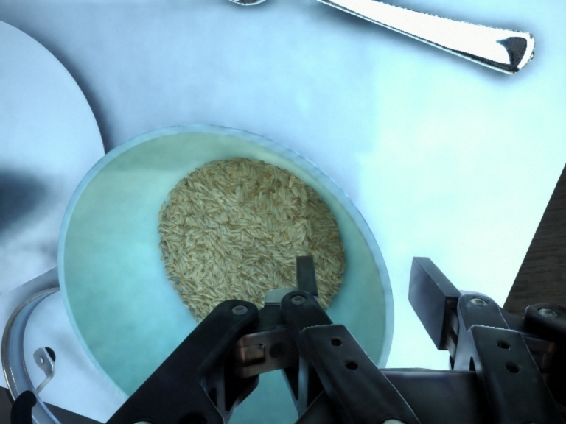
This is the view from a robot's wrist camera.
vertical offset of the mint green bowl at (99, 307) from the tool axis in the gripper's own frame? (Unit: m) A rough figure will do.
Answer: Down 0.03m.
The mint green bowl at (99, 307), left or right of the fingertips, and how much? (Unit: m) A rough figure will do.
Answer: Left 0.13m.
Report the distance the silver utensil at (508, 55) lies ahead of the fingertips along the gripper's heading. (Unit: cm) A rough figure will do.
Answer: 3cm.
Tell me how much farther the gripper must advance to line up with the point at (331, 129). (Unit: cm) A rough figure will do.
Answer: 5cm.
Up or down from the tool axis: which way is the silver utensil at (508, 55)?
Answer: Up.
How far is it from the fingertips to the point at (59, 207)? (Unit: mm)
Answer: 154mm.
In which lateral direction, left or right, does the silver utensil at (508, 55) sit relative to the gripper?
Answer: Right.
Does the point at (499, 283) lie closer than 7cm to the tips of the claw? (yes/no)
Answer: No.
